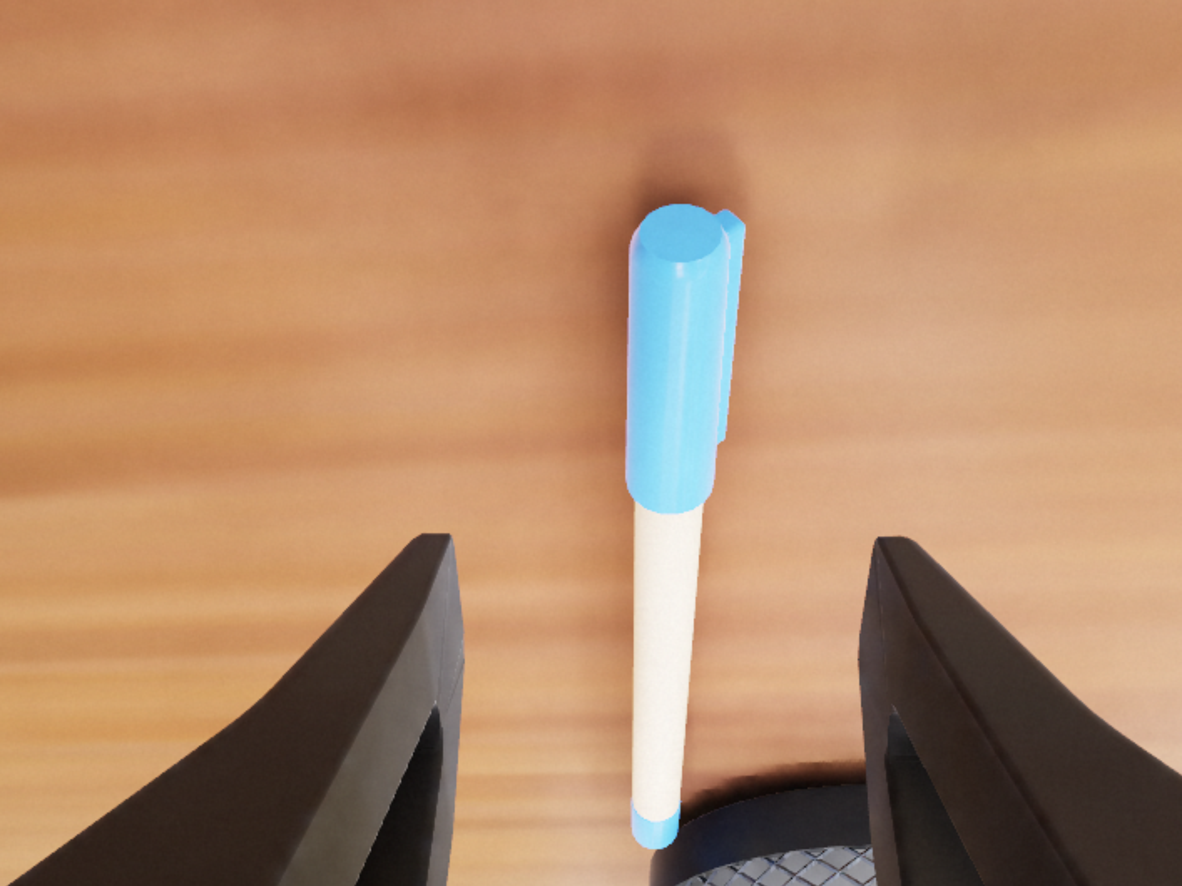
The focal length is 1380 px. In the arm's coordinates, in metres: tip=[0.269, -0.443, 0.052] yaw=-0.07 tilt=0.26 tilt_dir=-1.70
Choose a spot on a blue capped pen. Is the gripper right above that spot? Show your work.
Blue capped pen: pixel (662, 452)
Going straight down, the gripper lands at: (663, 382)
Error right in the picture ~ 0.001 m
Error up in the picture ~ -0.010 m
Picture right, in the arm's axes = (cos(yaw), sin(yaw)) = (cos(-0.07), sin(-0.07)) = (0.998, -0.070)
Picture up, in the arm's axes = (-sin(yaw), cos(yaw)) = (0.070, 0.998)
Move = error right * picture right + error up * picture up = 0.001 * (0.998, -0.070) + (-0.010) * (0.070, 0.998) = (0.000, -0.010) m
Target = tip + move = (0.269, -0.443) + (0.000, -0.010) = (0.269, -0.453) m
Distance to move = sqrt(0.000**2 + (-0.010)**2) = 0.010 m
Lined up (within 0.02 m)? 0.010 < 0.02, so yes
